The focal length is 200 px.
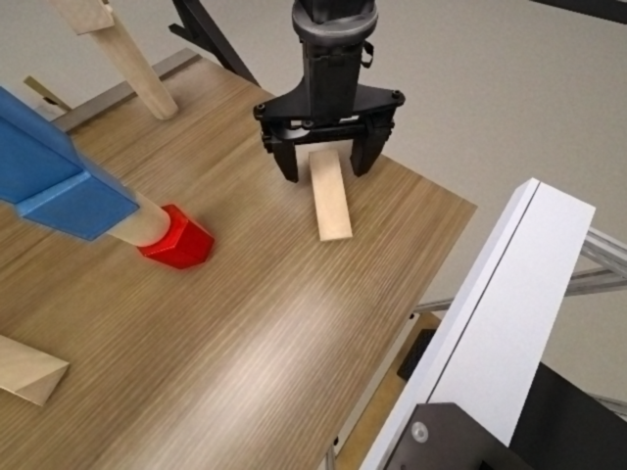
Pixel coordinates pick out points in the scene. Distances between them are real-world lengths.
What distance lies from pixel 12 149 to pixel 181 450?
178 millimetres

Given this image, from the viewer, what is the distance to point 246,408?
0.137m

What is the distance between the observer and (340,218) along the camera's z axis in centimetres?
18.5

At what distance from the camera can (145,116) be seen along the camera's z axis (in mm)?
258

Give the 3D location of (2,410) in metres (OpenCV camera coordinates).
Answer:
(-0.213, 0.120, 0.140)

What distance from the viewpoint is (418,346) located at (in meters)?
0.585

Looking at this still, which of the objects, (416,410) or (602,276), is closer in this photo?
(416,410)

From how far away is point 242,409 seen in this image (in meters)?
0.137

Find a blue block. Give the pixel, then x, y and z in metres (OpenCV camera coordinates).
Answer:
(66, 208), at (-0.113, -0.012, 0.094)

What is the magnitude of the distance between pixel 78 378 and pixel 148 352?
4.8cm

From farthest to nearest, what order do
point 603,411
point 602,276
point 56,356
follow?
point 603,411
point 602,276
point 56,356

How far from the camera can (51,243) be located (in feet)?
0.624

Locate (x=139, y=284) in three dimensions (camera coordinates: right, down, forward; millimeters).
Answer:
(-146, 42, 173)

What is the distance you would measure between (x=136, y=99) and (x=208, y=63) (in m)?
0.112

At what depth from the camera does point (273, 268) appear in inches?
6.89

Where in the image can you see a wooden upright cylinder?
(120, 37)

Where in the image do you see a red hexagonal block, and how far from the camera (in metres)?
(184, 247), 0.151 metres

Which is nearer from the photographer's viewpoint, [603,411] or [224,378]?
[224,378]

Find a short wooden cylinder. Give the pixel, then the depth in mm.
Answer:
(141, 233), 130 mm

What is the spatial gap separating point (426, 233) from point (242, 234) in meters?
0.167

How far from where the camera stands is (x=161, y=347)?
0.153 metres
